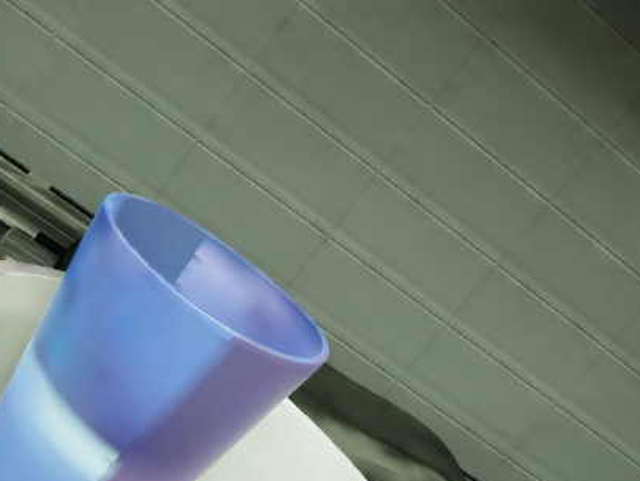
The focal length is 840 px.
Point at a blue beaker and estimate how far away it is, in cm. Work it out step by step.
Location: (81, 450)
Edge pixels: (20, 361), (215, 462)
Span in pixels = √((215 − 20)² + (462 − 361)²) = 220 px
Actual span ≈ 5.4 cm
Distance from the camera = focal length × actual span ÷ span in pixels = 840 × 5.4 ÷ 220 = 20.6 cm
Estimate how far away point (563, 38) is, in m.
0.484
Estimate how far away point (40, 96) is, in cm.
47.6
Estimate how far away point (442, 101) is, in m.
0.491
